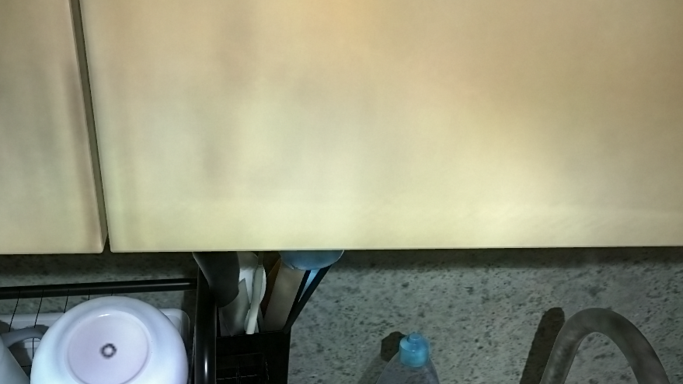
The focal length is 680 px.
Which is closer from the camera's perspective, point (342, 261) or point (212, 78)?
point (212, 78)

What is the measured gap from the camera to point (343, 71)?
0.255 metres

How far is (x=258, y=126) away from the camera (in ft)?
0.864

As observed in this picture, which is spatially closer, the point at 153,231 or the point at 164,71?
the point at 164,71

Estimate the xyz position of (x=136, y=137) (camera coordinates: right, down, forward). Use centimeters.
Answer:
(-7.9, -2.1, 25.9)

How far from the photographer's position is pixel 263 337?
0.632m

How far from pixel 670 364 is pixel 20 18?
0.853 meters

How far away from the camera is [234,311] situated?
1.909ft

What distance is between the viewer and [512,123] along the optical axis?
0.912 feet

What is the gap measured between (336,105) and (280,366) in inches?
17.61

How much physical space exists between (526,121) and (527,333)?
0.561m

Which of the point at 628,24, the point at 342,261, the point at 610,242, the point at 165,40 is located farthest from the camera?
the point at 342,261

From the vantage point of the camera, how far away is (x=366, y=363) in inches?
30.74

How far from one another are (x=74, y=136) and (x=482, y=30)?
0.520ft

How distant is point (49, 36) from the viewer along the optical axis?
0.232 meters

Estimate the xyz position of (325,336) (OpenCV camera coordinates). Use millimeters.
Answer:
(-17, 161, 749)

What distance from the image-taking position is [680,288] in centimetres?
77.6
